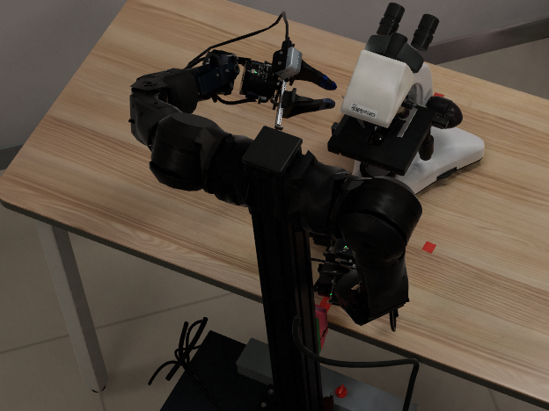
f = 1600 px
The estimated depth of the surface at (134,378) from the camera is 3.48 meters.
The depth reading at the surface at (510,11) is 3.90 meters.
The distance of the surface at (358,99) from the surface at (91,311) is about 1.23 meters.
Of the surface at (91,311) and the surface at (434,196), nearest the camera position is the surface at (434,196).
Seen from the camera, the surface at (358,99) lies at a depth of 2.57 meters.
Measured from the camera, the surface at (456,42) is 3.92 meters away.
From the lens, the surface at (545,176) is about 2.84 meters away.
